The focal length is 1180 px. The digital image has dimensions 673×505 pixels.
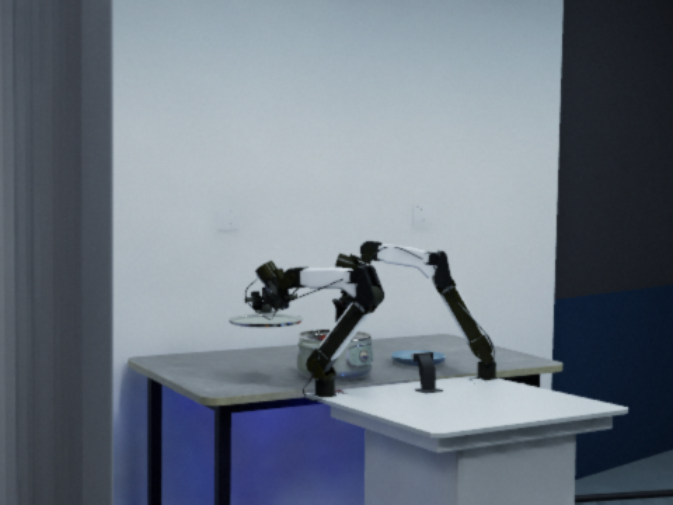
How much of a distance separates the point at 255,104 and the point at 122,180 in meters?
0.582

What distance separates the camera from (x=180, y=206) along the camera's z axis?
4.237 m

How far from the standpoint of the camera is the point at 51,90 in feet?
7.714

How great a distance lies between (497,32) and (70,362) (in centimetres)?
304.5

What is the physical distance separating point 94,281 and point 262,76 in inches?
89.76

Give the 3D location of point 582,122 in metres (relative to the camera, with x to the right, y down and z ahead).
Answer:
(1.101, -0.580, 5.275)

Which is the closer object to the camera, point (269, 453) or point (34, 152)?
point (34, 152)

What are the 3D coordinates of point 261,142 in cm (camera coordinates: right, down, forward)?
(-27.8, -40.8, 437.3)

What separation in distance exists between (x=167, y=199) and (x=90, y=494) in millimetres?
2096

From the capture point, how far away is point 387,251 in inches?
149.51

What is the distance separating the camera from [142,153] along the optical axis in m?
4.152

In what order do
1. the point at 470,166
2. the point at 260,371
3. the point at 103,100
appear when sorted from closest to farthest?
the point at 103,100 < the point at 260,371 < the point at 470,166

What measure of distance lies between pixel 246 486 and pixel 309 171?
121.1 centimetres

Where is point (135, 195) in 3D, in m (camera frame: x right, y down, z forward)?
(-0.707, -0.200, 4.152)

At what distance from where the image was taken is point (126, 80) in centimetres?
410.3

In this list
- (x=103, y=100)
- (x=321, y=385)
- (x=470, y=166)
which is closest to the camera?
(x=103, y=100)

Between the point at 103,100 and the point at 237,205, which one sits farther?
the point at 237,205

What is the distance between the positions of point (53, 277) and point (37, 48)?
0.478 meters

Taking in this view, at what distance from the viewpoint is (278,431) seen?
450.6cm

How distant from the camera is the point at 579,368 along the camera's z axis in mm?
5398

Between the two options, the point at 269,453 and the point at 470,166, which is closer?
the point at 269,453

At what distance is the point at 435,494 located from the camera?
10.583 ft

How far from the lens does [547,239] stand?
199.61 inches
